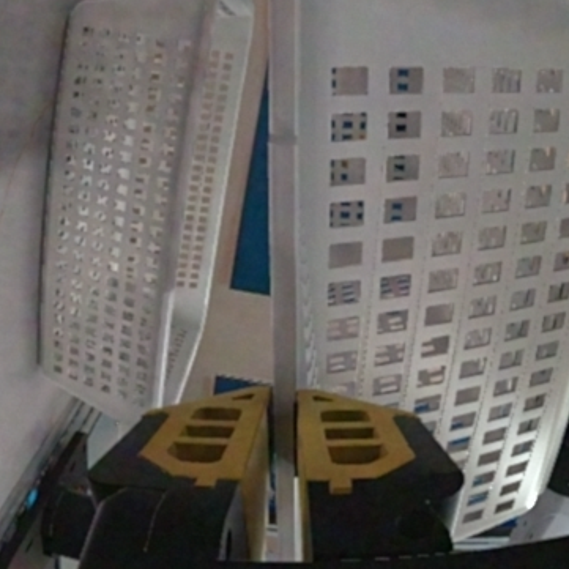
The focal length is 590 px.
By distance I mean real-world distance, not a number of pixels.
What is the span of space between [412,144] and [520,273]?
0.132m

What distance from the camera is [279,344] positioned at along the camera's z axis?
0.133 meters

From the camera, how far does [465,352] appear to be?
0.542ft

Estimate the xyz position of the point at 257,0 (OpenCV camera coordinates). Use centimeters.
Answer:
(-3.2, -31.5, 59.8)

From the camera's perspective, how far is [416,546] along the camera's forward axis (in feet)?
0.256

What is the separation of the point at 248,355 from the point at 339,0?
0.658 meters

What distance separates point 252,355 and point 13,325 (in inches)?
16.20

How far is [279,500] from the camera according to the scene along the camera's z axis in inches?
6.21

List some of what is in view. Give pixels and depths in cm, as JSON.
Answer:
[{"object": "white basket", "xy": [448, 185], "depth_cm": 14.0}]

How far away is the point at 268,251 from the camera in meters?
0.702

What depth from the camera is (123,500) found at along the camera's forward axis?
0.270ft

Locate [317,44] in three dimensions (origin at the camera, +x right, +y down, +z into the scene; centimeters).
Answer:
(0.7, -5.1, 11.8)

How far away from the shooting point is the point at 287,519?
16.0 centimetres

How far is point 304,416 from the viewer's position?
0.126m
